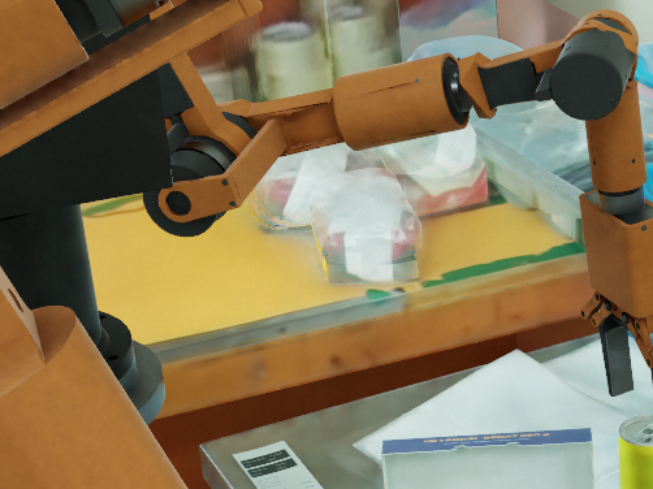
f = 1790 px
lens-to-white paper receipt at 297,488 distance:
1.72m
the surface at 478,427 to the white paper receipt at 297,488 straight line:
0.19m
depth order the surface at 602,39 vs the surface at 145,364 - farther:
the surface at 602,39
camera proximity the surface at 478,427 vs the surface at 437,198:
the surface at 478,427
